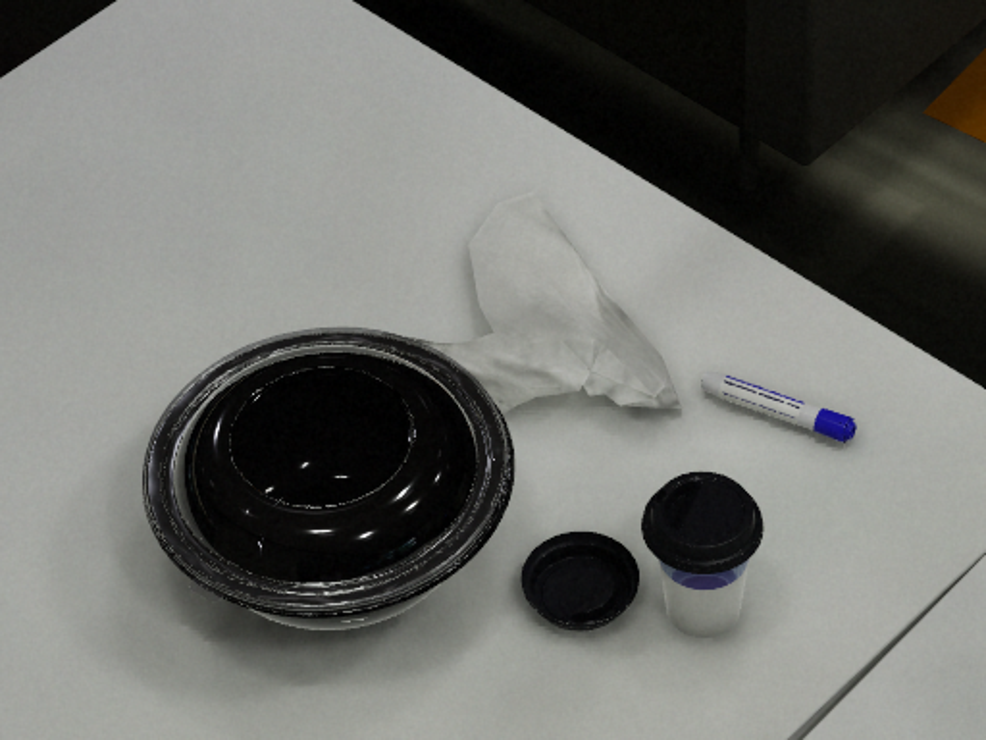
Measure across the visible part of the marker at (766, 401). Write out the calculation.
Real span ≈ 8.9 cm
Endpoints: (702, 379), (814, 418)
Apparent span = sqrt((814 - 702)^2 + (418 - 379)^2) = 119 px
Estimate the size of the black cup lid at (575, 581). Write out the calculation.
Real span ≈ 8.1 cm
Endpoints: (522, 581), (638, 581)
Apparent span = 638 - 522 = 116 px
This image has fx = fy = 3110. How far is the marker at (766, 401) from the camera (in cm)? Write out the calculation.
Distance from the camera = focal length * real span / apparent span = 3110 * 8.9 / 119 = 232.6 cm
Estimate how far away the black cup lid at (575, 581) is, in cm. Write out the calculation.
Distance from the camera = focal length * real span / apparent span = 3110 * 8.1 / 116 = 217.2 cm
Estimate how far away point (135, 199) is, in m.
2.468
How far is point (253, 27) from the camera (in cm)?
260.1
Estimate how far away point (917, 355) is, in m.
2.319
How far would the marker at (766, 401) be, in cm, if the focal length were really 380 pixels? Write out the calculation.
Distance from the camera = focal length * real span / apparent span = 380 * 8.9 / 119 = 28.4 cm
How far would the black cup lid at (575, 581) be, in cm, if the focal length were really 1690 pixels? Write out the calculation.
Distance from the camera = focal length * real span / apparent span = 1690 * 8.1 / 116 = 118.0 cm
